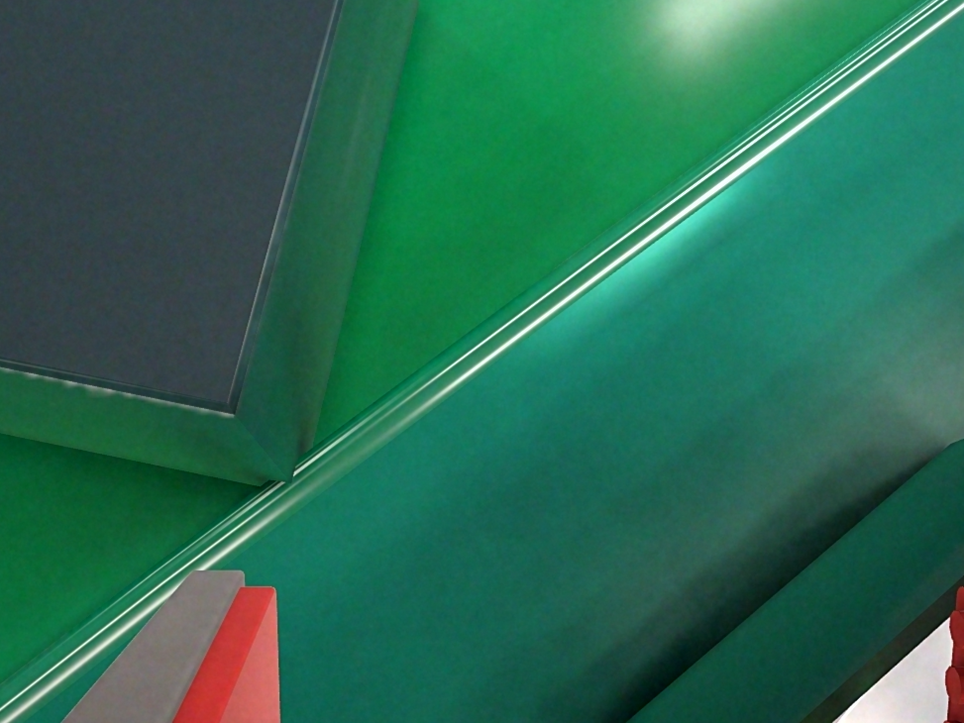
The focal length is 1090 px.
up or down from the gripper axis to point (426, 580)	down
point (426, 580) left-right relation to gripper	left
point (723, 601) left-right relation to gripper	right
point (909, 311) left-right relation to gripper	right
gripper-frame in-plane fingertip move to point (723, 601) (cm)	3.3 right; 3.0 down
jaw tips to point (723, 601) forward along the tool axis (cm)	8.8
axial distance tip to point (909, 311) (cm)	11.2
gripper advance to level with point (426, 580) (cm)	8.8
